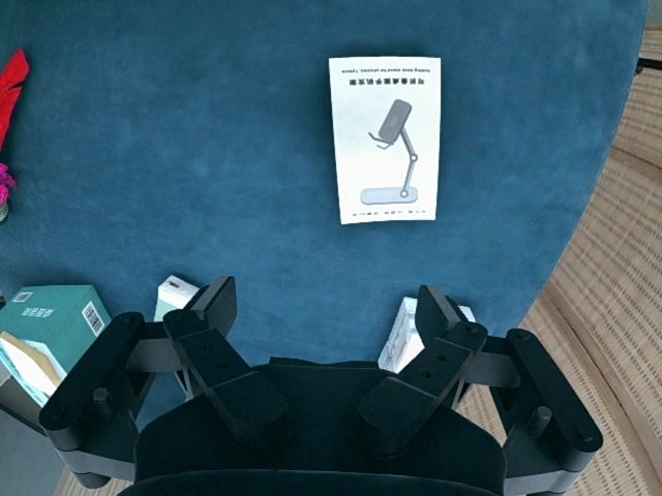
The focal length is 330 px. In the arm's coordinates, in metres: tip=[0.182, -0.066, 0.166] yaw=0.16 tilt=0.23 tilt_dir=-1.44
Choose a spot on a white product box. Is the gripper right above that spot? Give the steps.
White product box: at (388, 128)
Where the gripper would land: (331, 204)
Error right in the picture: about 0.033 m
Error up in the picture: about 0.066 m
Picture right, in the arm's axes = (cos(yaw), sin(yaw)) = (cos(0.16), sin(0.16)) = (0.987, 0.159)
Picture up, in the arm's axes = (-sin(yaw), cos(yaw)) = (-0.159, 0.987)
Move = error right * picture right + error up * picture up = 0.033 * (0.987, 0.159) + 0.066 * (-0.159, 0.987) = (0.022, 0.070) m
Goal = tip + move = (0.182, -0.066) + (0.022, 0.070) = (0.204, 0.004) m
Distance to move = sqrt(0.022^2 + 0.070^2) = 0.073 m
Lined up (within 0.02 m)? 0.073 >= 0.02, so no
